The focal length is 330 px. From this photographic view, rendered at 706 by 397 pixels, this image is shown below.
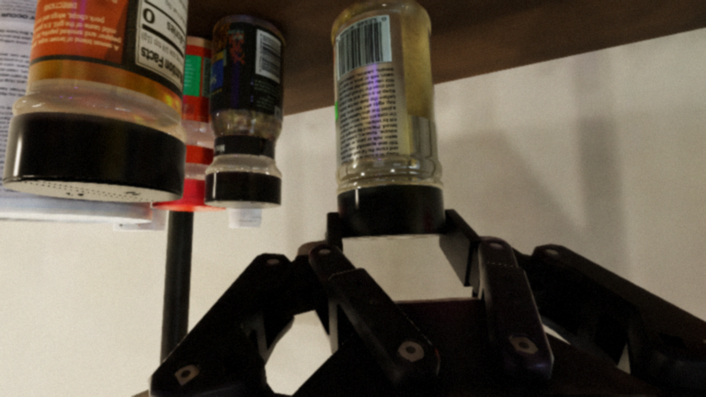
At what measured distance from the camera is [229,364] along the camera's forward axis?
0.245 ft

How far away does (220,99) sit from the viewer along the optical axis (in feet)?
0.71

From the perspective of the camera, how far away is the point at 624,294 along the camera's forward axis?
0.313 feet

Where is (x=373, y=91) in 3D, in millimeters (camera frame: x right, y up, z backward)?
(10, 50, -151)

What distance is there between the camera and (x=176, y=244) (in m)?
0.40

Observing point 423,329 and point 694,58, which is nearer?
point 423,329

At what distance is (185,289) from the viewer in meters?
0.41

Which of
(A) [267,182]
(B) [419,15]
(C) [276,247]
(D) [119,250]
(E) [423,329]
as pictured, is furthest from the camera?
(D) [119,250]

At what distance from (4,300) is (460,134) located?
1.22 meters

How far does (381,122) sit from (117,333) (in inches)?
31.02

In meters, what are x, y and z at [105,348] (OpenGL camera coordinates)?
(-0.520, -0.315, -0.683)

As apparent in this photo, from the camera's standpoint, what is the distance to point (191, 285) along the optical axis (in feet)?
1.95

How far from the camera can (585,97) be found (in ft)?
1.19

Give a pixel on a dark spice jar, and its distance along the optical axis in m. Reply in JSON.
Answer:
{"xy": [250, 117], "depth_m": 0.217}

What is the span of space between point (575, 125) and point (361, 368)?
399mm

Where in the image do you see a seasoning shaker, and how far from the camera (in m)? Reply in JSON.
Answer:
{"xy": [384, 67], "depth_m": 0.152}

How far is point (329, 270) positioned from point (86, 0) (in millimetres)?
124

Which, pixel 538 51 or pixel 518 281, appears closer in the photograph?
pixel 518 281

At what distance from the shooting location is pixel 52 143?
102 millimetres
